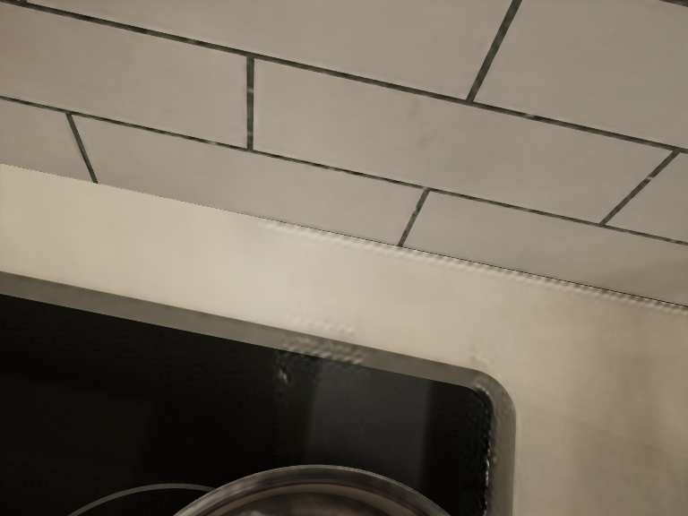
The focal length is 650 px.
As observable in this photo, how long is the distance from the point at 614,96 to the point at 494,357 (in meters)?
0.091

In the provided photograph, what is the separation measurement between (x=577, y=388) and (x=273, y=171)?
11.3 centimetres

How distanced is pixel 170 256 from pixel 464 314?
93 mm

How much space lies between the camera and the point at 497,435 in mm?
185

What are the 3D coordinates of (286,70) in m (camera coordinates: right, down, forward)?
(-0.013, -0.042, 0.146)

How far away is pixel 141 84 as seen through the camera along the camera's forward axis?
0.159 metres

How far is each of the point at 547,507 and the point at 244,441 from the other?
0.087 metres

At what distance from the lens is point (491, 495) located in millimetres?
178

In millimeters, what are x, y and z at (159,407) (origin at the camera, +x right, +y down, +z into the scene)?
(-50, 40, 176)

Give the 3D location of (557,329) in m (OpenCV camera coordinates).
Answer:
(0.068, 0.023, 0.207)

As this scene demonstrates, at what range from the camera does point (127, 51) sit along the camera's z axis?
0.149 metres

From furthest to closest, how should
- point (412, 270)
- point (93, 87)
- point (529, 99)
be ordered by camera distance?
point (412, 270) → point (93, 87) → point (529, 99)

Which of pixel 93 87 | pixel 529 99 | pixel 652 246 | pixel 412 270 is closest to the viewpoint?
pixel 529 99

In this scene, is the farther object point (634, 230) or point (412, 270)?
point (412, 270)

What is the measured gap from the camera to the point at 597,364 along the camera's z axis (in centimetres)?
20.4

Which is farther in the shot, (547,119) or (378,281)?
(378,281)

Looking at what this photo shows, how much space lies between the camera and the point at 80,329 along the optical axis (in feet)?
0.598

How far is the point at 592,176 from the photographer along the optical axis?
0.163 meters

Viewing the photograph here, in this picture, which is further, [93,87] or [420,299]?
[420,299]

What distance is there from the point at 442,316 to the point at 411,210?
3.6cm

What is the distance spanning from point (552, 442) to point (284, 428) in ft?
0.258

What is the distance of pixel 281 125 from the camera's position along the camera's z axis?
0.165 metres

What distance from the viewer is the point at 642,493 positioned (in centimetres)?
18.9
